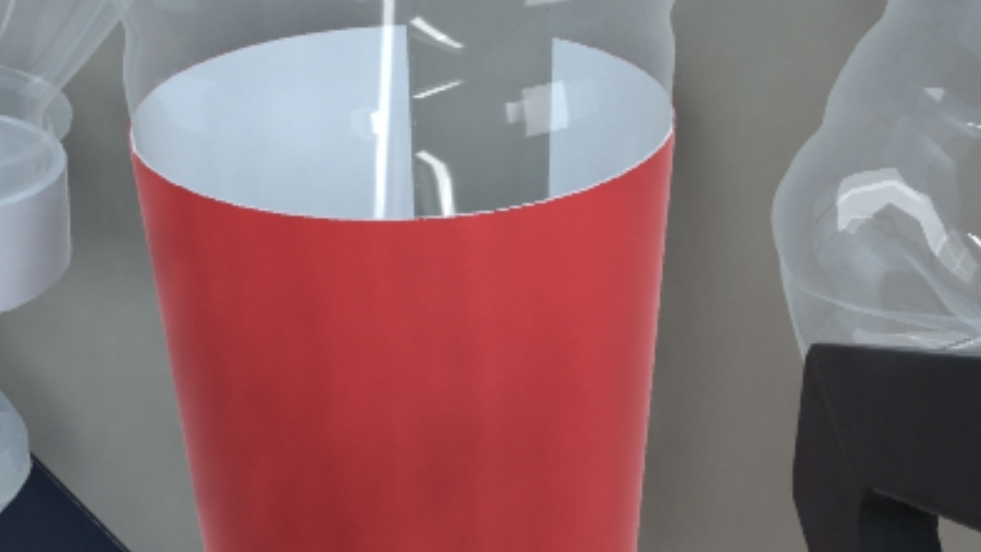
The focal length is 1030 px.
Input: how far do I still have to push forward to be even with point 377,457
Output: 0.017 meters
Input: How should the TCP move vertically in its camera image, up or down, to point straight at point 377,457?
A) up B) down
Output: B
